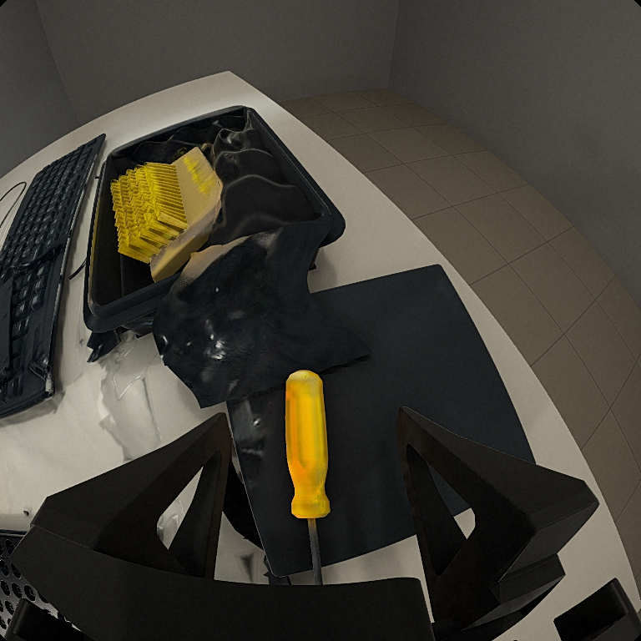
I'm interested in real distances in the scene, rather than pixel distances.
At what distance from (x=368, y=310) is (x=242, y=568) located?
0.170 m

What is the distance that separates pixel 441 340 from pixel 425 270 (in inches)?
1.89

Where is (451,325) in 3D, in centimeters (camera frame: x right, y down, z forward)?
(7.4, 0.3, 16.4)

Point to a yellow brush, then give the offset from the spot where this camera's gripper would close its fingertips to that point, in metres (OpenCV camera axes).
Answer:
(153, 214), offset (-0.119, -0.117, 0.083)

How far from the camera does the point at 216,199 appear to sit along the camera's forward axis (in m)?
0.228

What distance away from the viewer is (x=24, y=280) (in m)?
0.212

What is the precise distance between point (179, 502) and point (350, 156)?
5.866 feet

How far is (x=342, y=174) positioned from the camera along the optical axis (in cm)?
30.2

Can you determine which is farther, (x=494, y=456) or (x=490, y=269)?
(x=490, y=269)

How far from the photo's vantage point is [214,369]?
0.145 metres

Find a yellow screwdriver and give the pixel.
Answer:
[304, 447]

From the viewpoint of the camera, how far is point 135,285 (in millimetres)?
207

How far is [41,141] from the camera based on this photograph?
859 millimetres

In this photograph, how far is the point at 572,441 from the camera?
168mm

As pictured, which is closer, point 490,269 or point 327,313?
point 327,313

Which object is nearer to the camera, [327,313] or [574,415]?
[327,313]

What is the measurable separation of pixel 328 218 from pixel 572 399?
128.3 centimetres

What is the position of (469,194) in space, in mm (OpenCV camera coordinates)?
(814, -691, 1458)

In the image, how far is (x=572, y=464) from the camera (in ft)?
0.522
